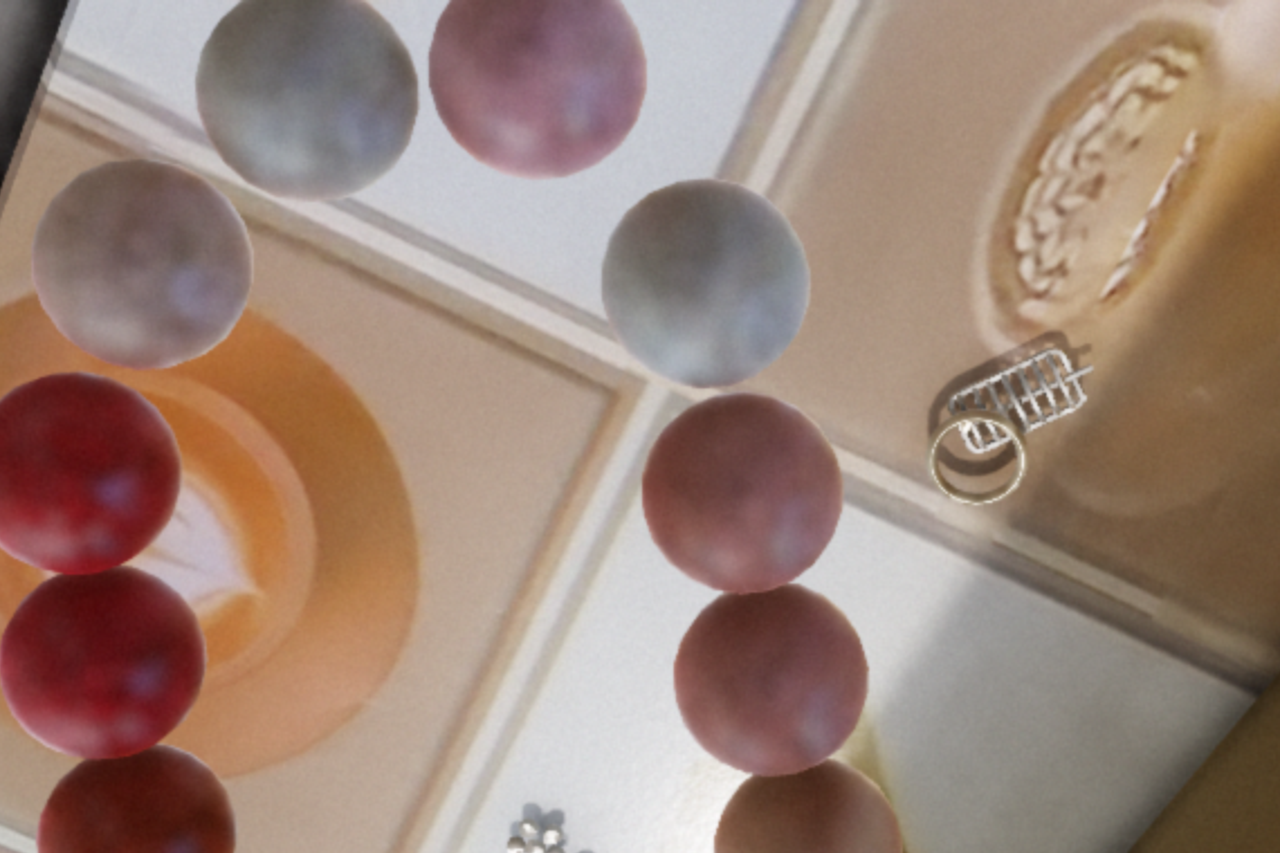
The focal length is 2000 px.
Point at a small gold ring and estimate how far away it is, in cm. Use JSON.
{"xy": [986, 499], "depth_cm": 25.5}
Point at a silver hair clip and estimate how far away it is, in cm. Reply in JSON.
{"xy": [989, 384], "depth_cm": 25.3}
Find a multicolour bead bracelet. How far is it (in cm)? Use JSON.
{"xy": [70, 674], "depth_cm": 9.1}
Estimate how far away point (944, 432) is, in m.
0.252
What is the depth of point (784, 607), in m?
0.093
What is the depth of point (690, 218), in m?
0.085
